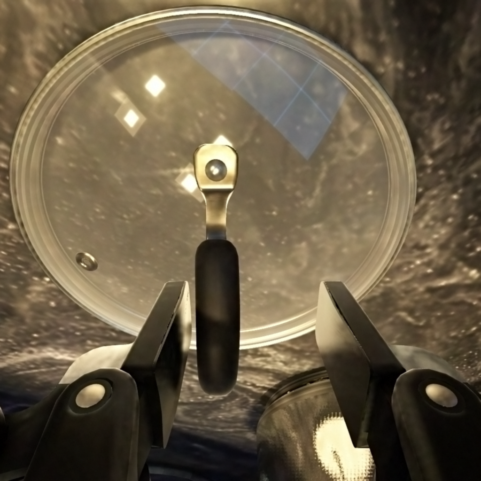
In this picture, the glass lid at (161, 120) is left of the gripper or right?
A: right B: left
B
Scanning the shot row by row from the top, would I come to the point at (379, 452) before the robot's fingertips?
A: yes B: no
B
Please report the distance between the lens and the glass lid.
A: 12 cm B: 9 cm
B
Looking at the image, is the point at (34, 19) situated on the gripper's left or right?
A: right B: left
B
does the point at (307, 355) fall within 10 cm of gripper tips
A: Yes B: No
B
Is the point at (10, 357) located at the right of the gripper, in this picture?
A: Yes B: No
B
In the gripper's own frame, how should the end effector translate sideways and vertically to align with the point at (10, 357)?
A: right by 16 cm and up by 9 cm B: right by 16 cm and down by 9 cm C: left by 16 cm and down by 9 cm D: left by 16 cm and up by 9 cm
C
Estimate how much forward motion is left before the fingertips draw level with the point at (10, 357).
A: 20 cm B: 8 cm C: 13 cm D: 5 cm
B
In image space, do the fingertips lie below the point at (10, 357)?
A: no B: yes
A
